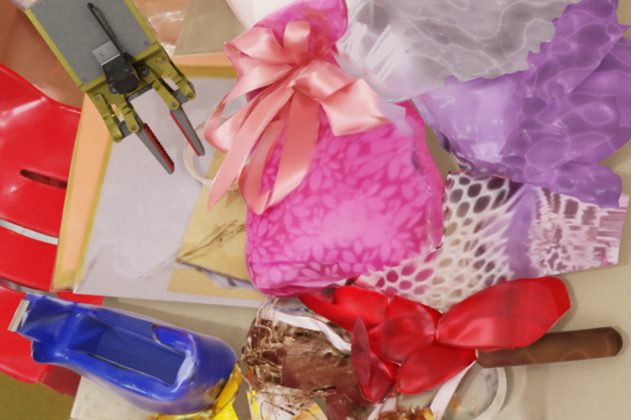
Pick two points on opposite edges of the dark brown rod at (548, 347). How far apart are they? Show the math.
Real span ≈ 12.9 cm
Endpoints: (476, 355), (622, 340)
Span in the image = √((622 − 476)² + (355 − 340)²) = 147 px
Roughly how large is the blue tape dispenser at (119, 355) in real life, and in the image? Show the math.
Real span ≈ 20.8 cm
Endpoints: (11, 321), (224, 388)
Span in the image = √((224 − 11)² + (388 − 321)²) = 223 px
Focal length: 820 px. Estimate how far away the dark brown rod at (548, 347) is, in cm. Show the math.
Depth = focal length × real span / span in the image = 820 × 12.9 / 147 = 72.0 cm
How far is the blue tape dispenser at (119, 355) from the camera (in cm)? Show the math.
Depth = focal length × real span / span in the image = 820 × 20.8 / 223 = 76.5 cm
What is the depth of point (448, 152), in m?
0.831
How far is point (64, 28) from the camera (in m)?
0.794
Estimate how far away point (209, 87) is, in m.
0.957
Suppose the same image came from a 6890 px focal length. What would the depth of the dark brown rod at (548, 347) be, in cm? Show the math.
Depth = focal length × real span / span in the image = 6890 × 12.9 / 147 = 604.6 cm
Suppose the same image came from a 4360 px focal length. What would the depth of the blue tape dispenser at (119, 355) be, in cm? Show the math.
Depth = focal length × real span / span in the image = 4360 × 20.8 / 223 = 406.7 cm
